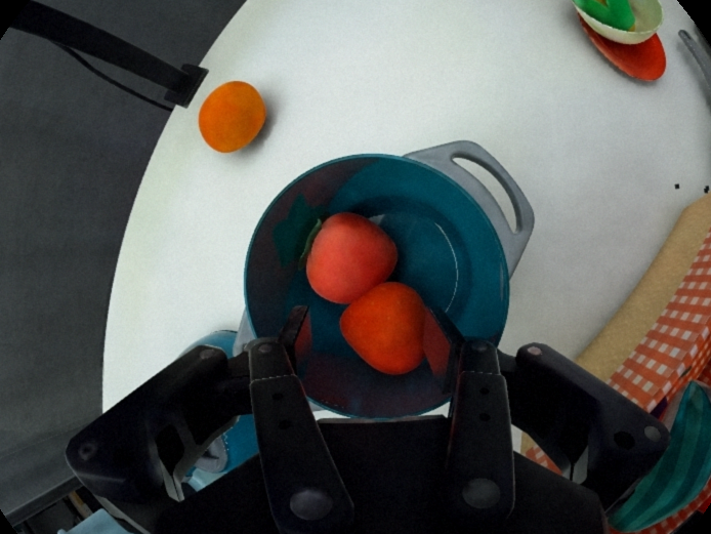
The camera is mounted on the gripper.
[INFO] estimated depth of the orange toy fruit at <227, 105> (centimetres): 17.0
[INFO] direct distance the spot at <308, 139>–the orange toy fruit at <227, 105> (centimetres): 6.6
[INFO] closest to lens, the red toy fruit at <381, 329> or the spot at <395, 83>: red toy fruit at <381, 329>
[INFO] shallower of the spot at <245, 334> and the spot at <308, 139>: spot at <245, 334>
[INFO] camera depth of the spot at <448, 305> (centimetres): 18.3
